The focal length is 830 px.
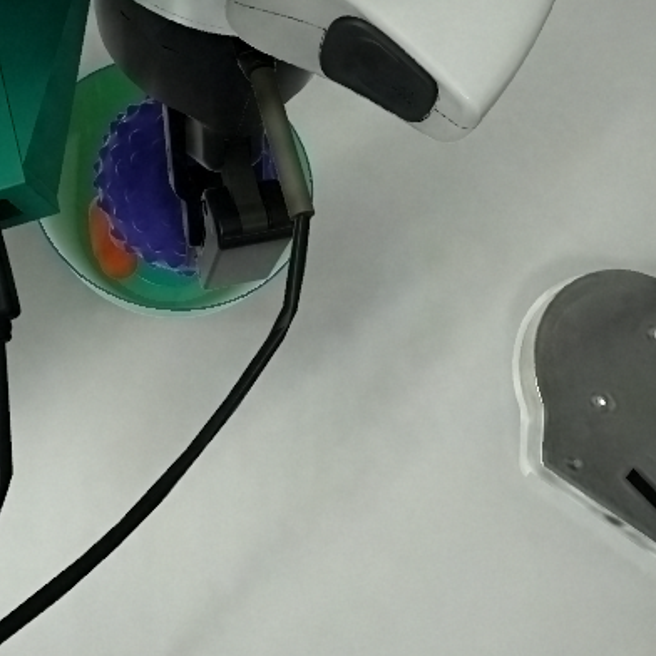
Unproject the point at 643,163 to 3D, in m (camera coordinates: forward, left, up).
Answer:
(0.631, -0.241, 0.126)

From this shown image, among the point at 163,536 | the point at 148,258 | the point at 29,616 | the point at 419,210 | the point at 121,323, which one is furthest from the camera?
the point at 419,210

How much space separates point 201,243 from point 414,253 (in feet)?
0.849

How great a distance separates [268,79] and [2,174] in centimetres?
7.6

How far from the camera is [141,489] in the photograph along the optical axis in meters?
0.477

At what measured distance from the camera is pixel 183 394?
499 mm

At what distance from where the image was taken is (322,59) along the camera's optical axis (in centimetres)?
20.2

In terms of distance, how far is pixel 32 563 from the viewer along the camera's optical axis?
1.486ft

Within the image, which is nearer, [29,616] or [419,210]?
[29,616]

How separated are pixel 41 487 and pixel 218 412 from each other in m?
0.302

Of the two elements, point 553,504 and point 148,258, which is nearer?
point 148,258

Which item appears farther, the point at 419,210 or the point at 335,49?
the point at 419,210

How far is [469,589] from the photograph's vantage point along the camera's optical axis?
50.4cm

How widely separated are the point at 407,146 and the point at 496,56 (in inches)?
15.46

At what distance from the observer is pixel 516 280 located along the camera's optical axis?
0.575 metres

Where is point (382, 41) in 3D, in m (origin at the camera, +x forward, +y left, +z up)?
(0.189, -0.012, 0.065)

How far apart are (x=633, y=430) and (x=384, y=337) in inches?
6.85

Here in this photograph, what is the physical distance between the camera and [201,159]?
28.2cm

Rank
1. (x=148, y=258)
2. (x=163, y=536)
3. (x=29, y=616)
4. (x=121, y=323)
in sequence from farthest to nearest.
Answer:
(x=121, y=323), (x=163, y=536), (x=148, y=258), (x=29, y=616)

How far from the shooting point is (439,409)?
534 mm

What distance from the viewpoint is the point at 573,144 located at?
62.1 centimetres

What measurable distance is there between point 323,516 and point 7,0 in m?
0.365

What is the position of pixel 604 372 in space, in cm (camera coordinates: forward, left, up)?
(54.6, -18.3, -2.9)
